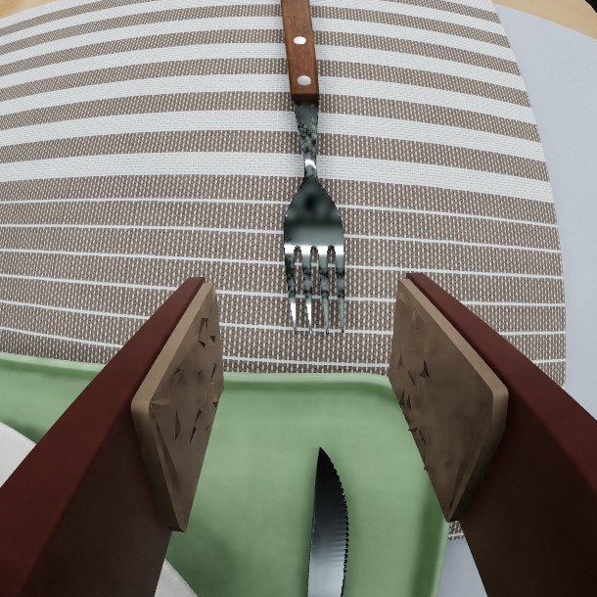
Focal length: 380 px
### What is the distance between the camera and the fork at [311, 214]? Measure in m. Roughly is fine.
0.15 m.

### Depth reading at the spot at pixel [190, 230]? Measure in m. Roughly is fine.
0.15 m.

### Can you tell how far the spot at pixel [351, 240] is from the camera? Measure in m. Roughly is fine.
0.15 m.

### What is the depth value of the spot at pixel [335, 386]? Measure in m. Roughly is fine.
0.13 m.

